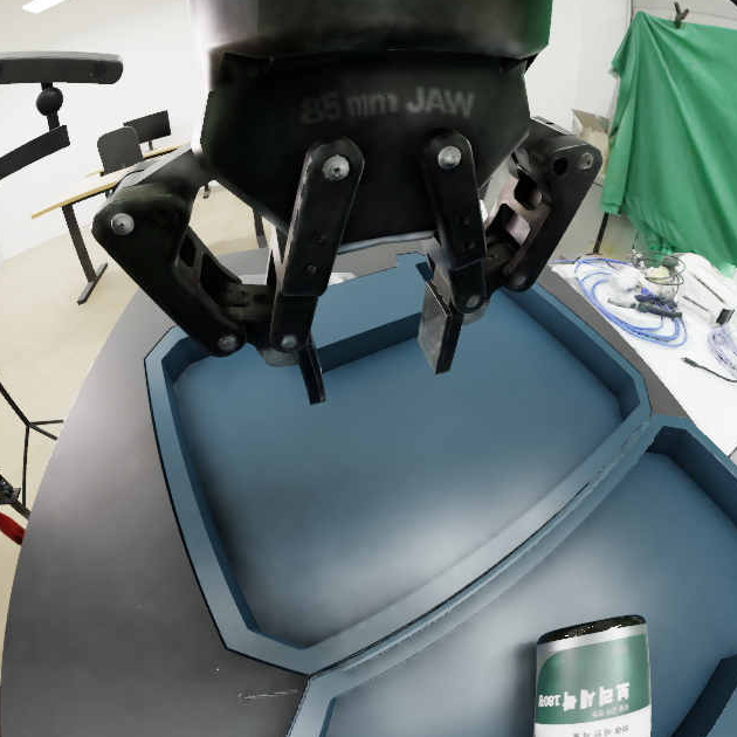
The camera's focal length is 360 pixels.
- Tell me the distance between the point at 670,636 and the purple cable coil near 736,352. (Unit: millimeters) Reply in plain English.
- roughly 546 mm
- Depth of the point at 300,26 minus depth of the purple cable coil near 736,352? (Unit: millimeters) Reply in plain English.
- Close to -368 mm.
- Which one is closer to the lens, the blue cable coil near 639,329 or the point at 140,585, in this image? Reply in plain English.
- The point at 140,585 is closer.
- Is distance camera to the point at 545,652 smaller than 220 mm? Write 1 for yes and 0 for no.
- 1
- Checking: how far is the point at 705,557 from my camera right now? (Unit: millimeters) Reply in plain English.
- Roughly 174 mm.
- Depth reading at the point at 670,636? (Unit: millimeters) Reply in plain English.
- Somewhere near 139 mm.
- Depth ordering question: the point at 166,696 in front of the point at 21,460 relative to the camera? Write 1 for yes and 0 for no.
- 1
